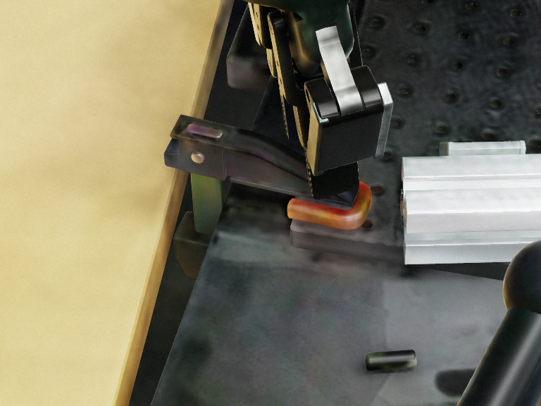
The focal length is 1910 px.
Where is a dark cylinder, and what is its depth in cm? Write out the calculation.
Position in the image: (386, 360)
Endpoints: (364, 362), (416, 358)
Span in pixels = √((416 − 364)² + (362 − 358)²) = 52 px
Real span ≈ 2.5 cm
Depth = focal length × real span ÷ span in pixels = 1910 × 2.5 ÷ 52 = 91.8 cm
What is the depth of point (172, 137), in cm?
97.3
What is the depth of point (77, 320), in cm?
96.5
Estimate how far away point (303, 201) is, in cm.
97.1
